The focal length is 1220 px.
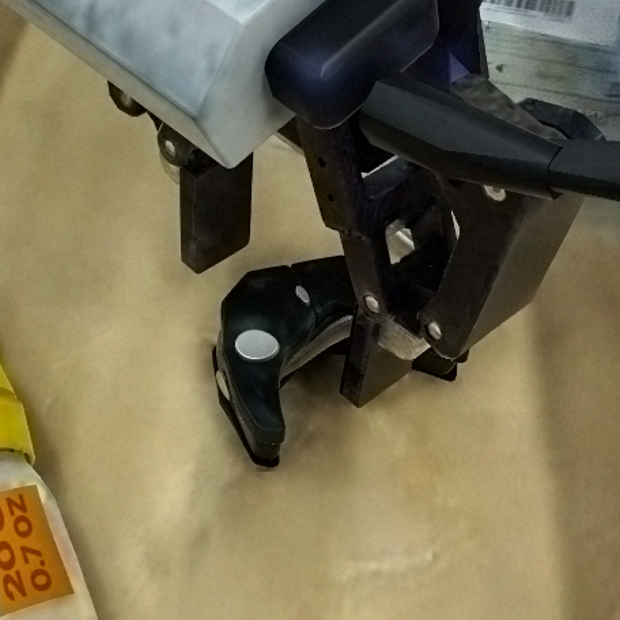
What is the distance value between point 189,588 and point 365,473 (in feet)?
0.188

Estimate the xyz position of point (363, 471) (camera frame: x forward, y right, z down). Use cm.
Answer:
(32.7, 1.4, 4.3)

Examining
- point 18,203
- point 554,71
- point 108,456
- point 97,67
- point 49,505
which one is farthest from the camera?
point 554,71

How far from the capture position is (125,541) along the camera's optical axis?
30.7 centimetres

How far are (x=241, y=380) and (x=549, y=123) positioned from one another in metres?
0.115

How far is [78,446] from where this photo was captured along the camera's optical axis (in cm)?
32.7

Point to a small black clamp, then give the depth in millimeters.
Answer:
(278, 326), 331 millimeters

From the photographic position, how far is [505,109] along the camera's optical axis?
0.245 metres

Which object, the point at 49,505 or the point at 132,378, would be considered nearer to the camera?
the point at 49,505

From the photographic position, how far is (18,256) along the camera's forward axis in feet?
1.238

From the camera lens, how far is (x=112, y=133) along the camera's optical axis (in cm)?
42.4

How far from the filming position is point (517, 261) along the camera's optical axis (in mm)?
253

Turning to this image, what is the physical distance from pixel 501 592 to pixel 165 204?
17.0 centimetres

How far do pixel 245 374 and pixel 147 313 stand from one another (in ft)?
0.182

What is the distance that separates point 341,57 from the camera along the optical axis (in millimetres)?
138

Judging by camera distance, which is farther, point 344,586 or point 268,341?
point 268,341

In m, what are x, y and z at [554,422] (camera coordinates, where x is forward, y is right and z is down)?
(0.343, 0.068, 0.031)

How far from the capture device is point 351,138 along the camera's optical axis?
262mm
